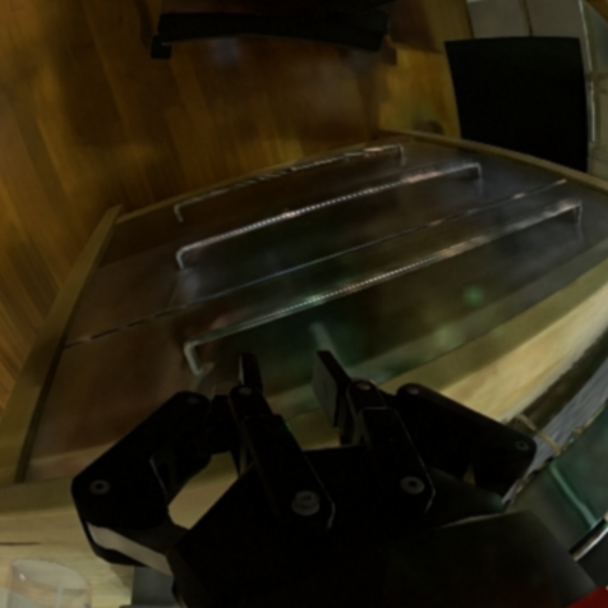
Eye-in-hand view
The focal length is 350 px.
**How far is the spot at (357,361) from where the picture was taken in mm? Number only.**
258

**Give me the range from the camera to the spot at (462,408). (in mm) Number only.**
114

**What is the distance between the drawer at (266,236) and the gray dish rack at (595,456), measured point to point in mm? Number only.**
441

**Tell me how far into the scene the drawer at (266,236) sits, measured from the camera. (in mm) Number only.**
475

